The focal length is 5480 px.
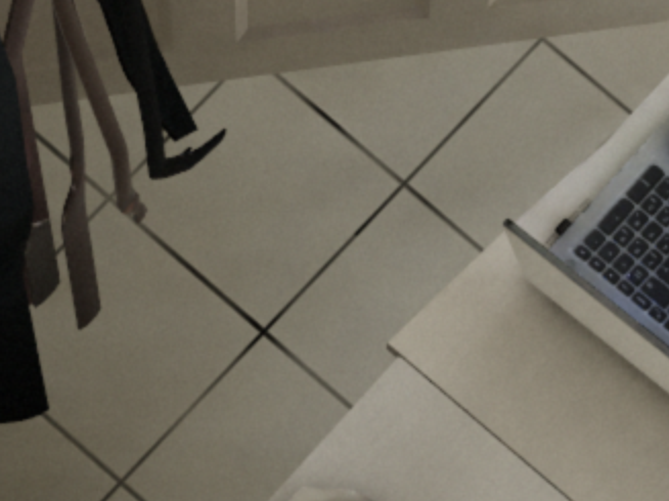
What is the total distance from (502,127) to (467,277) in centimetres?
85.5

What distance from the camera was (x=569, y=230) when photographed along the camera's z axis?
177.54 inches

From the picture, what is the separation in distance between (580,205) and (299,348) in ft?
2.623

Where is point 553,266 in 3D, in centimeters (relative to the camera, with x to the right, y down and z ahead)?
(17.1, 1.3, 427.1)

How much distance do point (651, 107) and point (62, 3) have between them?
73.3cm

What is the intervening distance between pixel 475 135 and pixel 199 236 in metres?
0.288

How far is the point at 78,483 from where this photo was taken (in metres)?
5.246

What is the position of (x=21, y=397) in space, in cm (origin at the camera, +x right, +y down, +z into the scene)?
(-27.7, 13.0, 484.9)

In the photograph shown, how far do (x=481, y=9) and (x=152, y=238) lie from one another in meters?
0.391

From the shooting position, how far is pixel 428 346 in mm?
4492

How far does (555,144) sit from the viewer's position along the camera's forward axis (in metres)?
5.349

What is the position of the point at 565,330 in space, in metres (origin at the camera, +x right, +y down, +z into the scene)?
(0.190, 0.066, 4.499)

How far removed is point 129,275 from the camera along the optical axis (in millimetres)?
5309

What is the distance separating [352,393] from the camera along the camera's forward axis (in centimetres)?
527.2

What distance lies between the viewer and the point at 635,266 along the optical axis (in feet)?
14.763

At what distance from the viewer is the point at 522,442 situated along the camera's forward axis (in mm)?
4467

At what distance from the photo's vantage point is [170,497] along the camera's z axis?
5.241 m

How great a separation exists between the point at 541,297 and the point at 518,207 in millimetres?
825
